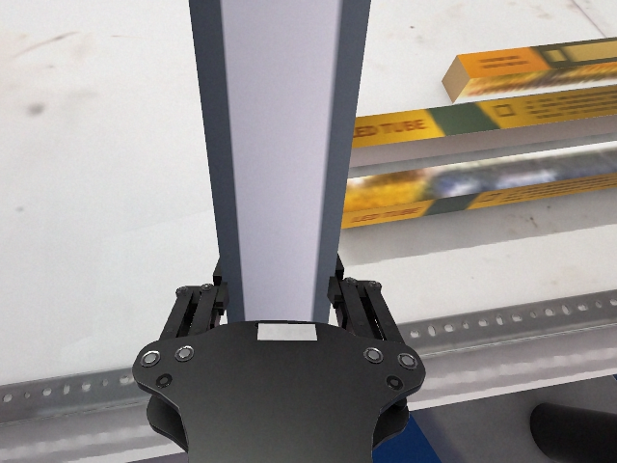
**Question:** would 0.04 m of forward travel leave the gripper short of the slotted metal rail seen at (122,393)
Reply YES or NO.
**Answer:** YES

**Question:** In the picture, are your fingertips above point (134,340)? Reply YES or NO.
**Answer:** YES.

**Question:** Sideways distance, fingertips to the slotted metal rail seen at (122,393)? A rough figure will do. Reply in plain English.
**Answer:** Measured sideways from the fingers, the position of the slotted metal rail seen at (122,393) is 0.16 m left.

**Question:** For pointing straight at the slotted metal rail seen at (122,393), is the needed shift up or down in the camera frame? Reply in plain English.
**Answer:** Pointing the TCP at the slotted metal rail seen at (122,393) means moving it in the image down.

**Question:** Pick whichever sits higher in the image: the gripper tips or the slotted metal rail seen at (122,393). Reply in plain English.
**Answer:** In the image, the gripper tips appear higher than the slotted metal rail seen at (122,393).

